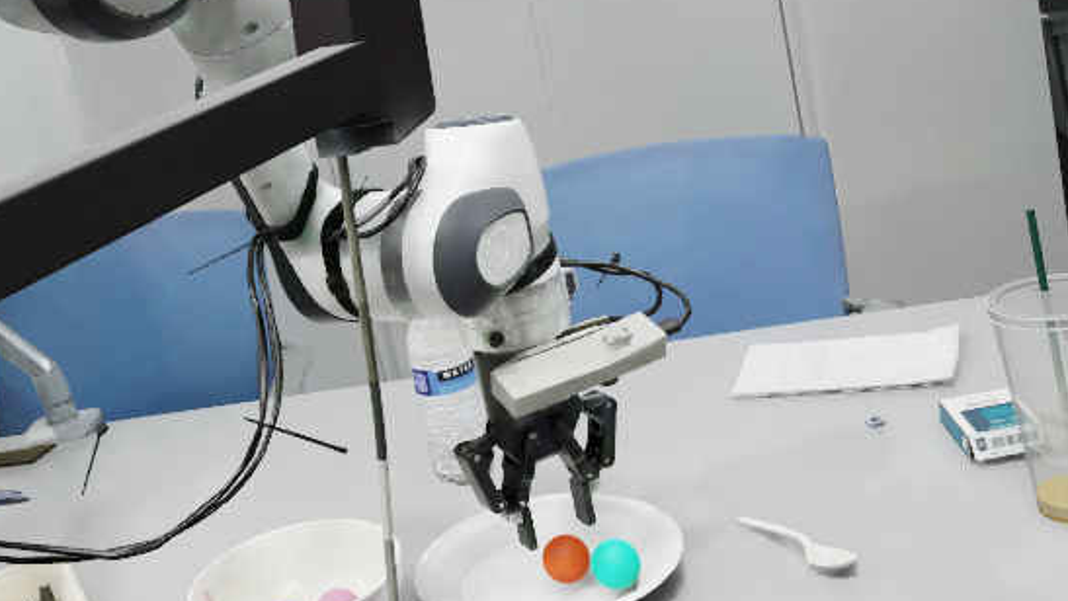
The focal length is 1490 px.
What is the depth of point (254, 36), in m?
0.879
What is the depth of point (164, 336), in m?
2.316
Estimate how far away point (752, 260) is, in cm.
191.6
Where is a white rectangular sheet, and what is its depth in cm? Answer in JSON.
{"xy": [832, 369], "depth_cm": 152.8}
